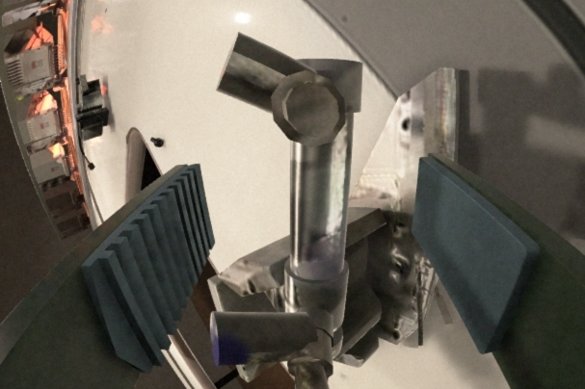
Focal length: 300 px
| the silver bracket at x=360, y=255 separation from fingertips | 0.045 metres. |
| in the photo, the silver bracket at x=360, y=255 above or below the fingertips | Below. |
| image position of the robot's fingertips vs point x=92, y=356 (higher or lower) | Higher. |
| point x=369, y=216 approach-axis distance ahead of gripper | 0.031 metres. |
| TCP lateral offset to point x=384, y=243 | 0.033 metres to the right. |
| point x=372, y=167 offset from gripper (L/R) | 0.026 metres to the right. |
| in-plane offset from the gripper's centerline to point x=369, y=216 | 0.024 metres to the right / 0.020 metres down. |
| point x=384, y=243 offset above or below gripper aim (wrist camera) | 0.035 metres down. |
